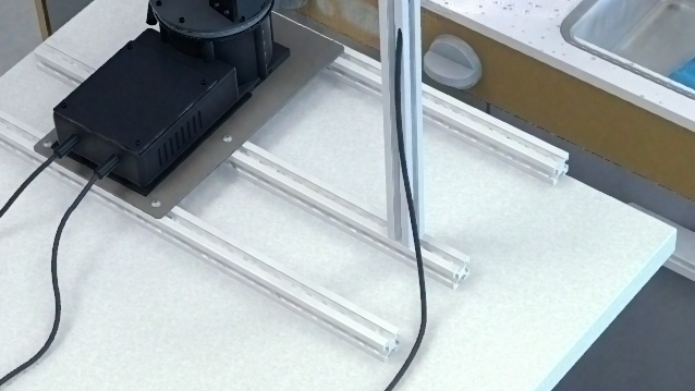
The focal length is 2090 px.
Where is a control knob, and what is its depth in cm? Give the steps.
Position in the image: (440, 62)
Endpoints: (429, 50), (476, 81)
Span in the image = sqrt((476 - 429)^2 + (81 - 50)^2) = 56 px
Actual span ≈ 5.3 cm
Depth = focal length * actual span / span in the image = 2090 * 5.3 / 56 = 197.8 cm
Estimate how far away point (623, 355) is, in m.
2.009
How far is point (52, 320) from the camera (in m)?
1.539
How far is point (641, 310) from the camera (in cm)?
194.6
